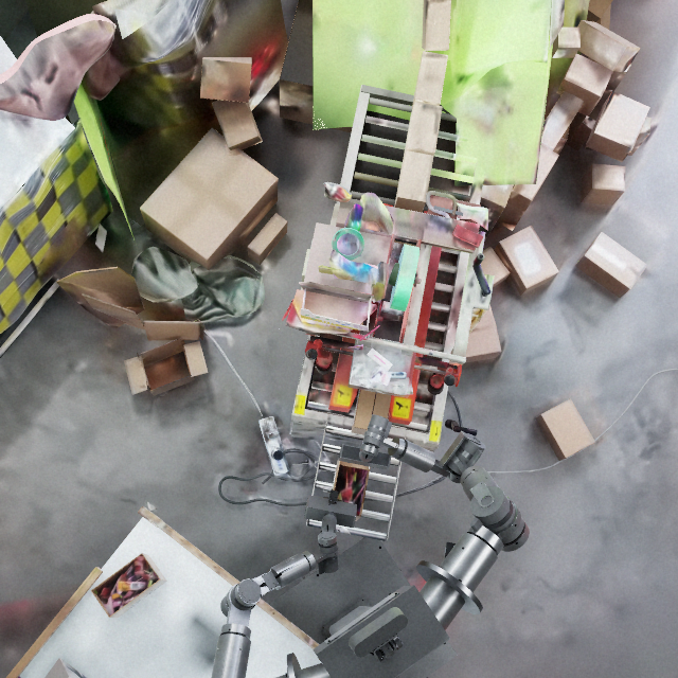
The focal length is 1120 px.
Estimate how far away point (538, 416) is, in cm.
452.8
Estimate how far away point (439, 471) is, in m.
3.569
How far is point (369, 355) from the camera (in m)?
3.781
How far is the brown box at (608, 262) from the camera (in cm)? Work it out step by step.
Physical size ≈ 23.7 cm
Endpoints: (588, 248), (635, 282)
Size in pixels = √((635 - 588)² + (282 - 248)²) = 58 px
Depth = focal length × physical size / size in pixels = 1120 × 23.7 / 58 = 457.7 cm
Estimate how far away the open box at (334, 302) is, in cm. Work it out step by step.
Physical size ≈ 12.5 cm
Endpoints: (330, 323), (337, 287)
Size in pixels = √((337 - 330)² + (323 - 287)²) = 37 px
Depth = focal length × physical size / size in pixels = 1120 × 12.5 / 37 = 378.4 cm
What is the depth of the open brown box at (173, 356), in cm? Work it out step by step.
Physical size ≈ 31.5 cm
Endpoints: (124, 360), (203, 354)
Size in pixels = √((203 - 124)² + (360 - 354)²) = 79 px
Depth = focal length × physical size / size in pixels = 1120 × 31.5 / 79 = 446.6 cm
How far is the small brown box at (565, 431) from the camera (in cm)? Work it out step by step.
Physical size ≈ 19.8 cm
Endpoints: (552, 407), (577, 451)
Size in pixels = √((577 - 552)² + (451 - 407)²) = 51 px
Depth = focal length × physical size / size in pixels = 1120 × 19.8 / 51 = 434.8 cm
